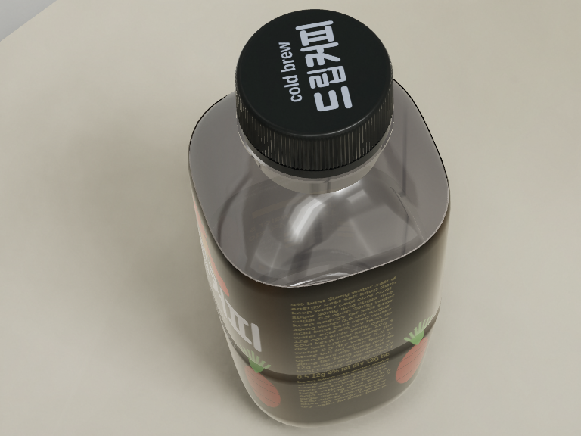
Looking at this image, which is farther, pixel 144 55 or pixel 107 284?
pixel 144 55

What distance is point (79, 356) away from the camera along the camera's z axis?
0.55 m

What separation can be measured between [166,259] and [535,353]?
0.13 m

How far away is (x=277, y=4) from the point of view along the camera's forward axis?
0.62 m

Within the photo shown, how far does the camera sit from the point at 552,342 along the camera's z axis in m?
0.55

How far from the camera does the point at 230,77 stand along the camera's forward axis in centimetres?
60.2

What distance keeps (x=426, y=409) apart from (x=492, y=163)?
0.317 ft

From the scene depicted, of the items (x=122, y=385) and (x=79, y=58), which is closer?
(x=122, y=385)

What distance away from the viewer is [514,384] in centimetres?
54.0

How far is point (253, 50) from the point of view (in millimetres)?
408

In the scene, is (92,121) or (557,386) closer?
(557,386)

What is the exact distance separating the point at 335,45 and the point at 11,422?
200 mm

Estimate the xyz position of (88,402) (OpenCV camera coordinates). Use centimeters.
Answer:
(-6.7, 6.1, 54.2)

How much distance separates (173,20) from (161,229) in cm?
8.9

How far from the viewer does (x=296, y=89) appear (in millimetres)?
402

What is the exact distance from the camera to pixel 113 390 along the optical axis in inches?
21.40

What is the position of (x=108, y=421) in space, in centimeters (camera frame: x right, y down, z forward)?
(-6.0, 6.7, 53.8)

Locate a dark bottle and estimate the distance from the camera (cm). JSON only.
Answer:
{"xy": [308, 331], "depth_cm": 45.2}
